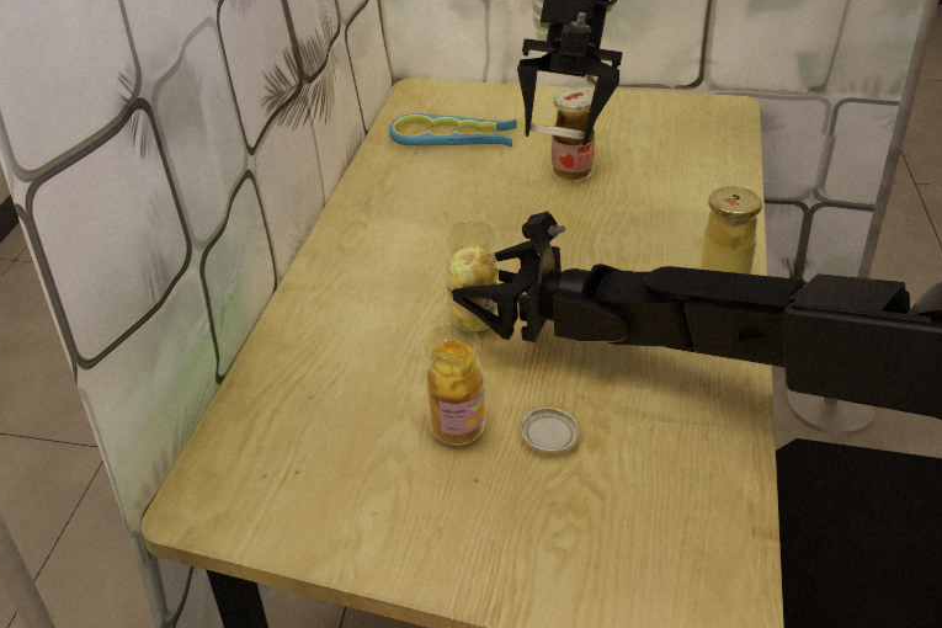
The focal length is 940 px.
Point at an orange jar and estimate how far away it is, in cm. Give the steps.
Pixel: (458, 422)
Opposite edges: (450, 322), (457, 445)
Span in pixels = √((457 - 450)² + (445 - 322)²) = 123 px
Real span ≈ 13.2 cm
Distance = focal length · real span / span in pixels = 940 · 13.2 / 123 = 100.9 cm
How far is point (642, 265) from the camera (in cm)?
119.9
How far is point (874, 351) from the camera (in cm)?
79.4
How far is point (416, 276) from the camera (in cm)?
123.2
